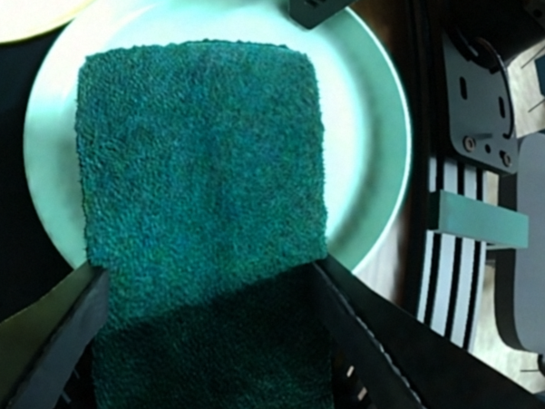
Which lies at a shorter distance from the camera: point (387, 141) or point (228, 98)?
point (228, 98)
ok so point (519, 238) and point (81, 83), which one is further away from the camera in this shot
point (519, 238)
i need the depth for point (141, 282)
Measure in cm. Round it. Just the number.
7
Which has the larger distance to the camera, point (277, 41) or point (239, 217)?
point (277, 41)
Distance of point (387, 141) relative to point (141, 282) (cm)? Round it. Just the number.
15
